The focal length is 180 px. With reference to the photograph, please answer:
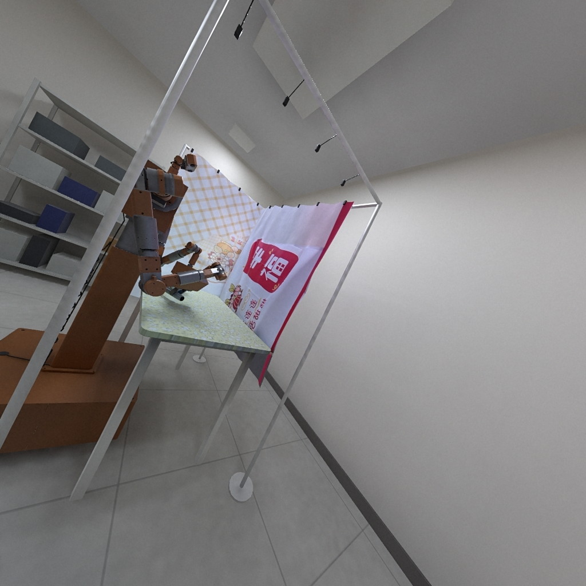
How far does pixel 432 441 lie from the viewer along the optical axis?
1071mm

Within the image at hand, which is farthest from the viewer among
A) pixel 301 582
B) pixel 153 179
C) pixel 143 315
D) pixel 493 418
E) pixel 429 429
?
pixel 429 429

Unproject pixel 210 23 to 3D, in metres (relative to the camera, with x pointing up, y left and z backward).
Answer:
(0.643, 0.196, -0.430)

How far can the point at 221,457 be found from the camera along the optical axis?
1.091 m

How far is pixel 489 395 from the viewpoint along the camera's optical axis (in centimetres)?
98.4

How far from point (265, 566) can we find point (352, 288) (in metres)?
1.759

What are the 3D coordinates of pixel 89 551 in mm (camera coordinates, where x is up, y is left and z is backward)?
(-866, 682, -605)

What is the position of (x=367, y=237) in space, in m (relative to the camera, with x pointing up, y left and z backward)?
(0.595, -0.797, -1.924)

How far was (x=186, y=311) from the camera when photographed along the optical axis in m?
0.967

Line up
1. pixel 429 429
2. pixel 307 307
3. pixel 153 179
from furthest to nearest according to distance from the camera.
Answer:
pixel 307 307
pixel 429 429
pixel 153 179

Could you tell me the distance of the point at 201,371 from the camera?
5.810 feet

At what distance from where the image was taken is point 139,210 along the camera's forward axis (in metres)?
0.621

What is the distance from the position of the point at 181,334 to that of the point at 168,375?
1.147 metres

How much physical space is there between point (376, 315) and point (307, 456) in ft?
4.087

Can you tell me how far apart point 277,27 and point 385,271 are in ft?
5.081

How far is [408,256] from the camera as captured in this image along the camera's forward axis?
155.4 centimetres

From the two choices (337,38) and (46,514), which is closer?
(46,514)

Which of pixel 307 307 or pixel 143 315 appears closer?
pixel 143 315

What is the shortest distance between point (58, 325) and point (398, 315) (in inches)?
68.18

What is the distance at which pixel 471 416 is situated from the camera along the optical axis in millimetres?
1002

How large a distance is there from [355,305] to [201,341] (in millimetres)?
1399

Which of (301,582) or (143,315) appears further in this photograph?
(301,582)

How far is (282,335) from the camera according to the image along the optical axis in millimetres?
2306
